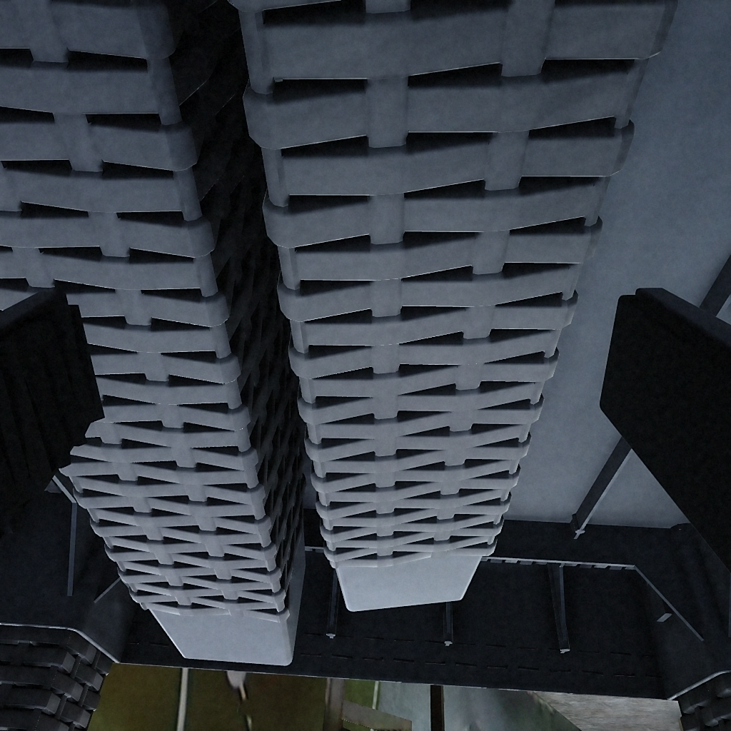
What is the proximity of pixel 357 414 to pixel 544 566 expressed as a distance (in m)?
0.28

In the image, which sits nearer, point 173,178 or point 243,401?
point 173,178

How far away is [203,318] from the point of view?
123mm

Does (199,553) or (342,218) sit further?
(199,553)

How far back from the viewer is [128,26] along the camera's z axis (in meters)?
0.08

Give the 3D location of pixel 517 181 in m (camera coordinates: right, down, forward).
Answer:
(0.024, -0.029, 0.091)

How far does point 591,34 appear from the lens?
7.5cm

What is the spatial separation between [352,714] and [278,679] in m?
0.51

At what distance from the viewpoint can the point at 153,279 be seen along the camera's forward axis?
0.12 m

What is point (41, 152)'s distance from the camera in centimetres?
10.0

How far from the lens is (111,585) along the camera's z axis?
305mm

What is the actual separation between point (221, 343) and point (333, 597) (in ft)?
0.84

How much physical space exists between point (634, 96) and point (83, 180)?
0.09 meters

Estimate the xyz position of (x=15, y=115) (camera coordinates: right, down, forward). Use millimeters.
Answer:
(-59, -42, 97)

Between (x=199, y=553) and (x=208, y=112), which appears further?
(x=199, y=553)

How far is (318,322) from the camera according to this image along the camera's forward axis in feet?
0.37

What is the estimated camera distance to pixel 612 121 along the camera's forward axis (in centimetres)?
8.6
